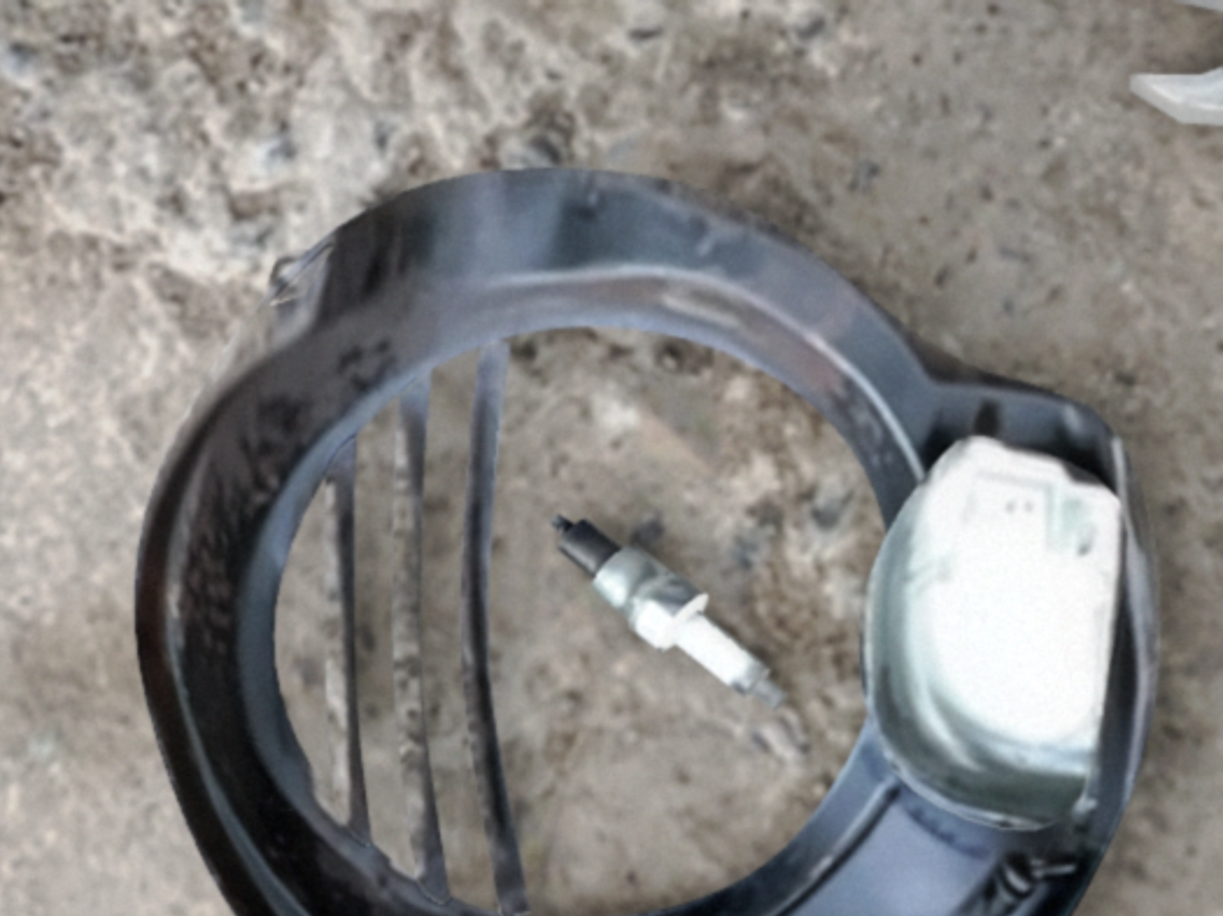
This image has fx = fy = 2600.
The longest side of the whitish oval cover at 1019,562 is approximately 103 mm.
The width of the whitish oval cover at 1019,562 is 69 mm.
